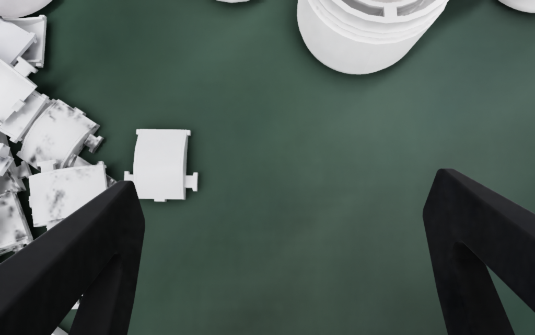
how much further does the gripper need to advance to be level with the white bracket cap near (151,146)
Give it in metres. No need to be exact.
0.07 m

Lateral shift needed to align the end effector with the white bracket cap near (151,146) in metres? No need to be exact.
left 0.05 m

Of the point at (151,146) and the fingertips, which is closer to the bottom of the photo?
the fingertips

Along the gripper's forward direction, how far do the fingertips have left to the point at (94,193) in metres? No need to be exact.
0.05 m

